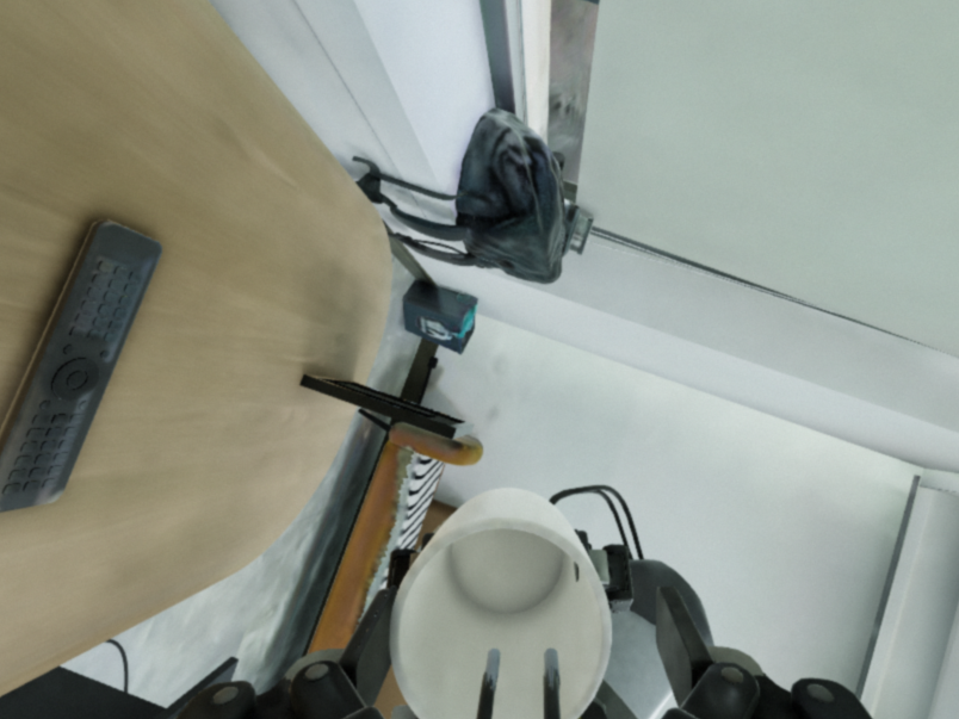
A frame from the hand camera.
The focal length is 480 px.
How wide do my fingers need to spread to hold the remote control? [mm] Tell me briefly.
My estimate is 48 mm.

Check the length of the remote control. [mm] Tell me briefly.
182 mm end to end.

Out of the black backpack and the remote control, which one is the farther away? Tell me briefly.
The black backpack is the farther one.

